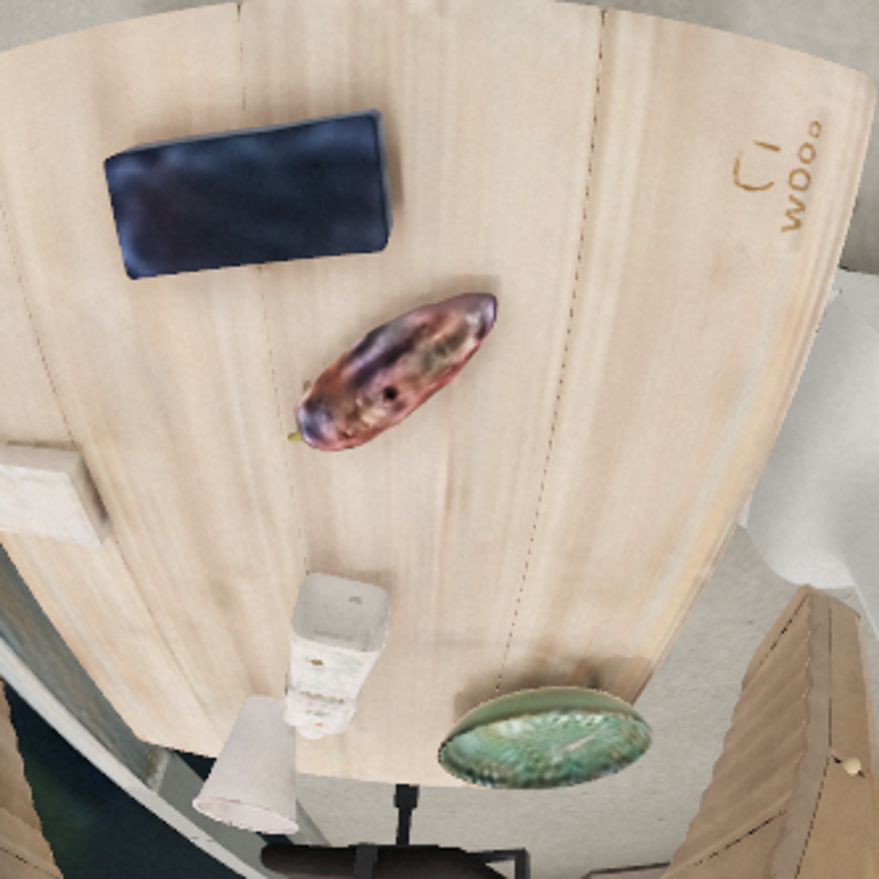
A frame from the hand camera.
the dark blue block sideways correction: Left by 4.5 cm
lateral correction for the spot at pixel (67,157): Left
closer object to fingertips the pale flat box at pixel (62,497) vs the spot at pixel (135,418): The spot at pixel (135,418)
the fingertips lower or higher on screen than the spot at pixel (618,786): Higher
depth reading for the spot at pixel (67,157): 25.1 cm
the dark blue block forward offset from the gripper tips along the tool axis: 17.3 cm
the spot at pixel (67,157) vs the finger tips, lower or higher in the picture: Higher
